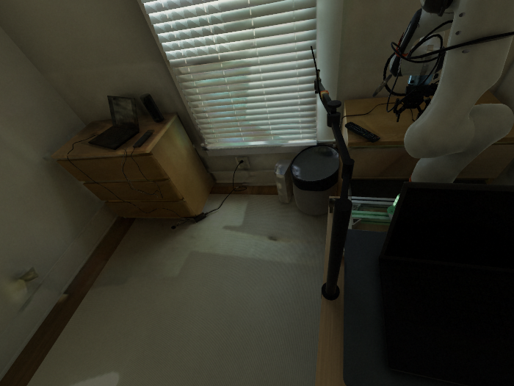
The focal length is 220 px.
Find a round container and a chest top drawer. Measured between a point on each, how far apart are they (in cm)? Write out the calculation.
Round container: pixel (316, 202), depth ≈ 166.8 cm
Chest top drawer: pixel (111, 165), depth ≈ 155.4 cm
Difference across the image ≈ 149.3 cm
Depth difference = 166.8 - 155.4 = 11.4 cm
Distance = √(difference across the image² + depth difference²) = √(149.3² + 11.4²) = 149.7 cm
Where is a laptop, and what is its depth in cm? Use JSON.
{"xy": [457, 307], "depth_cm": 48.2}
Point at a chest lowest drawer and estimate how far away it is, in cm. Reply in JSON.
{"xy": [175, 206], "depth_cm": 185.2}
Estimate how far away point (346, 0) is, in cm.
110.4
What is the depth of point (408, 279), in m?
0.536
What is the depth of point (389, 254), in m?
0.562
